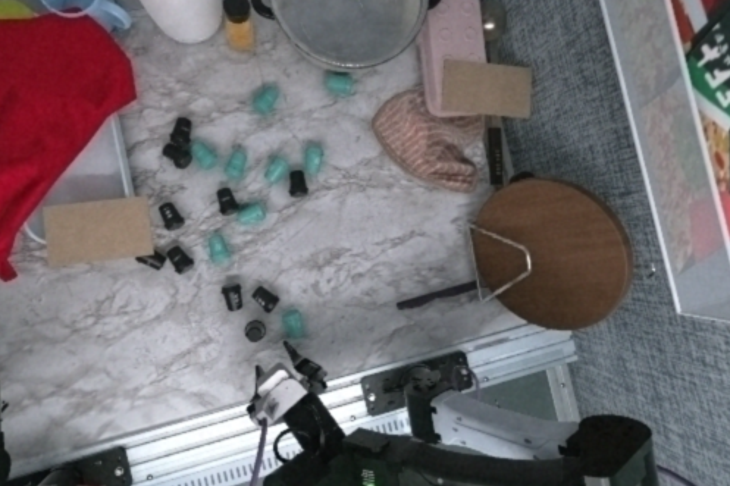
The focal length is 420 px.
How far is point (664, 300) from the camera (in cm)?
59.9
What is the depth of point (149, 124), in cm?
73.0
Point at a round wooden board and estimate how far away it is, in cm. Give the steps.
Position in the image: (582, 297)
Edges: (536, 177), (579, 328)
Size in pixels = sqrt((579 - 536)**2 + (328 - 177)**2) = 157 px
Physical size ~ 24.0 cm
Depth = focal length * physical size / size in pixels = 420 * 24.0 / 157 = 64.2 cm
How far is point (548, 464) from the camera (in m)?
0.42
